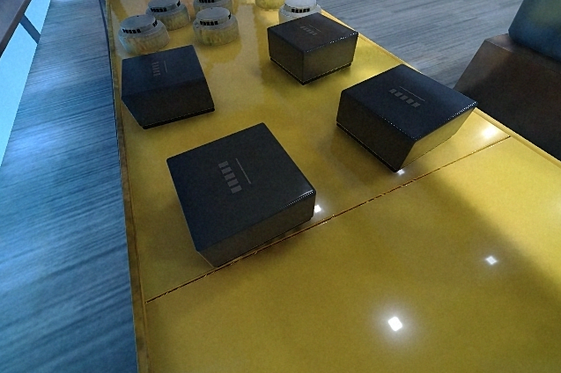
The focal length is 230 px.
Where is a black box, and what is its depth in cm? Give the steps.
Location: (298, 43)
Edge pixels: (271, 60), (358, 33)
Apparent size = √((358 − 271)² + (60 − 33)²) = 91 px
Real size ≈ 15.5 cm
Distance = focal length × real size / apparent size = 230 × 15.5 / 91 = 39.2 cm
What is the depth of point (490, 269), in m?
0.215
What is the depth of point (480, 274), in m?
0.213
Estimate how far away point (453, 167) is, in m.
0.284
